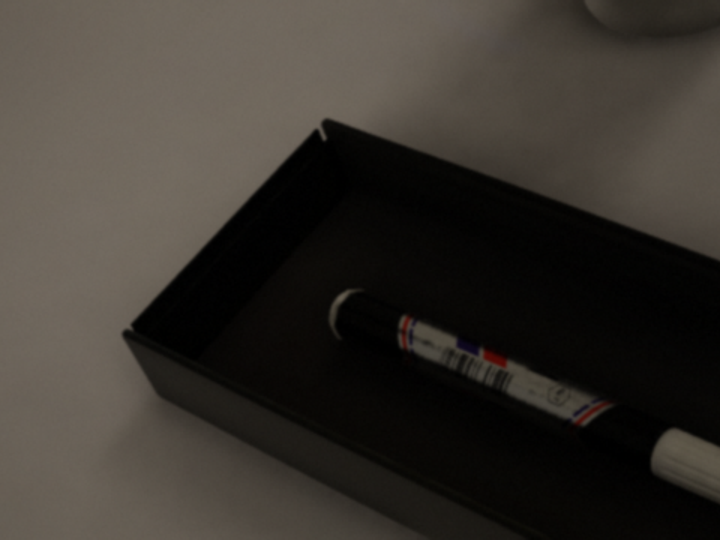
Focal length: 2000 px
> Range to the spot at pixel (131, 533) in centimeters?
~58.1 cm
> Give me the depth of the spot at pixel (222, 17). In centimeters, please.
~73.3 cm
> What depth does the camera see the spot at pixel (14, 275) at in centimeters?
~67.4 cm
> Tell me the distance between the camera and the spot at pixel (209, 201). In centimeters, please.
~66.7 cm
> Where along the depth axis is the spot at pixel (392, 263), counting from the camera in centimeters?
~61.8 cm
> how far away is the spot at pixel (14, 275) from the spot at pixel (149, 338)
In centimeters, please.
~9.4 cm
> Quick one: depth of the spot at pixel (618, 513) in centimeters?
~52.9 cm
